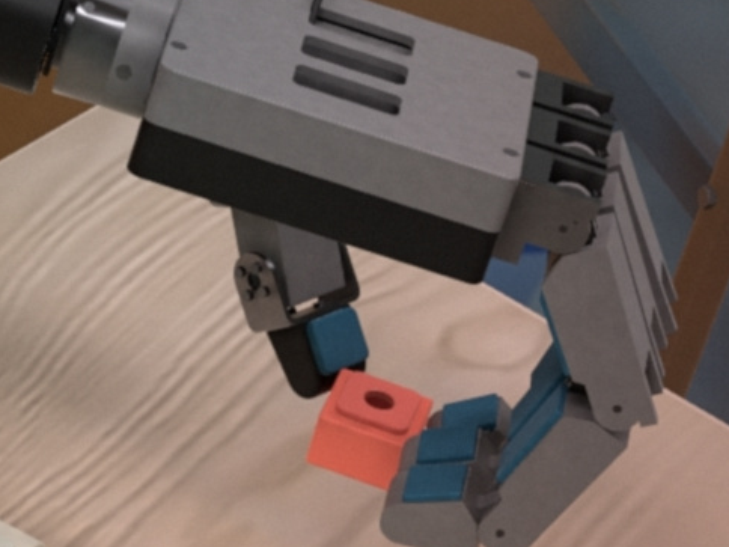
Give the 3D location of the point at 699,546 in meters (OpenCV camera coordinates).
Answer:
(0.118, 0.096, 1.859)

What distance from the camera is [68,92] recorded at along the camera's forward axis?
5.276 feet

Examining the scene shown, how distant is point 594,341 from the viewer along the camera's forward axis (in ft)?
5.223

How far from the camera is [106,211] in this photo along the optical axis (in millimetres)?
1938

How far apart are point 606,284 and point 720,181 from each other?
966mm

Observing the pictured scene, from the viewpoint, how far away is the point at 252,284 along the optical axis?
1.708m

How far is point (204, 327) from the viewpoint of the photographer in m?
1.891

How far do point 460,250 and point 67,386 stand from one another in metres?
0.296

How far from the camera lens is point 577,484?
1612 mm

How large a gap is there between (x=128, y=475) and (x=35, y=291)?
0.107 meters

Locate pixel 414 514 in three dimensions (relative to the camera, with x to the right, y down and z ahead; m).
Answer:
(0.016, 0.074, 1.624)

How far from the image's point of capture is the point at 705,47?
2684 mm

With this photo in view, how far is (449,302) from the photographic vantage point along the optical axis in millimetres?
1948
